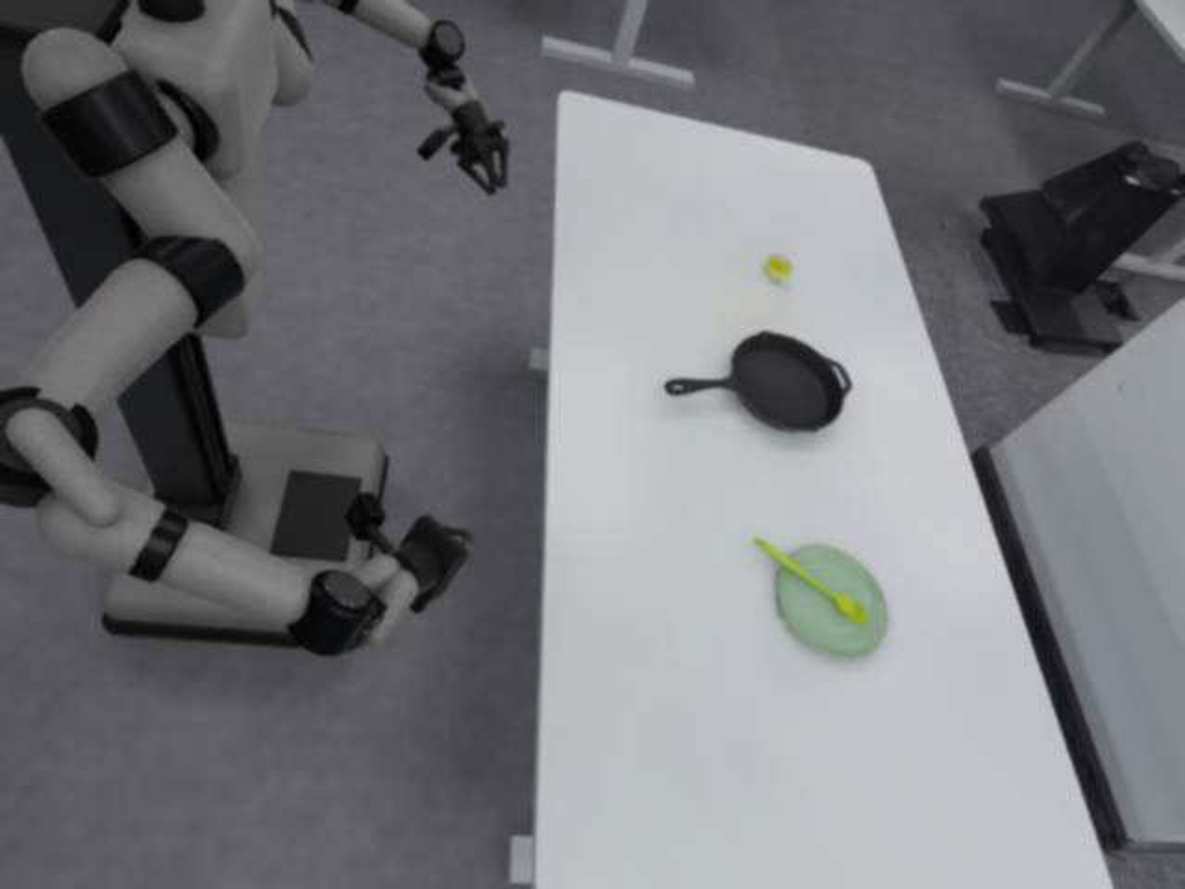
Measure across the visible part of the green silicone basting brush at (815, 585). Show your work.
Real span ≈ 18.4 cm
Edges: (764, 551), (866, 619)
Span in the image = sqrt((866 - 764)^2 + (619 - 551)^2) = 123 px
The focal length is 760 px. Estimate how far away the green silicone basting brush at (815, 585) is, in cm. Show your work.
Distance from the camera = focal length * real span / span in the image = 760 * 18.4 / 123 = 113.7 cm
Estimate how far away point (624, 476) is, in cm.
120.7
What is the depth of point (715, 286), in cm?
151.1
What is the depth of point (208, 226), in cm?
73.9
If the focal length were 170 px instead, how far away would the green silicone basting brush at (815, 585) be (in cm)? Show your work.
Distance from the camera = focal length * real span / span in the image = 170 * 18.4 / 123 = 25.4 cm
